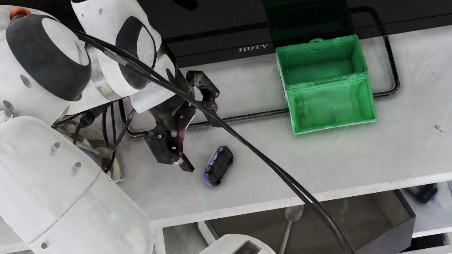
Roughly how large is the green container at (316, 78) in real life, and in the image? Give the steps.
Actual size ≈ 15.1 cm
Edges: (317, 38), (333, 127)
Size in pixels = √((333 − 317)² + (127 − 38)²) = 90 px
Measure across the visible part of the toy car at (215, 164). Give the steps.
Actual size ≈ 3.4 cm
Edges: (208, 160), (226, 170)
Size in pixels = √((226 − 208)² + (170 − 160)²) = 21 px
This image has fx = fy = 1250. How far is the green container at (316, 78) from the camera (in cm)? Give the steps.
Depth = focal length × actual size ÷ size in pixels = 1250 × 15.1 ÷ 90 = 209.7 cm
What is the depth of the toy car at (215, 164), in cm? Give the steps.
Depth = focal length × actual size ÷ size in pixels = 1250 × 3.4 ÷ 21 = 202.4 cm
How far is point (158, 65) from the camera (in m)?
1.809
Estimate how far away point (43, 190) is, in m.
1.245
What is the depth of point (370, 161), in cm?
201.8
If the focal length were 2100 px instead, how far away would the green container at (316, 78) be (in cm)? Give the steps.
Depth = focal length × actual size ÷ size in pixels = 2100 × 15.1 ÷ 90 = 352.3 cm
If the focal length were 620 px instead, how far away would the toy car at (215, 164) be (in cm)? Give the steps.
Depth = focal length × actual size ÷ size in pixels = 620 × 3.4 ÷ 21 = 100.4 cm
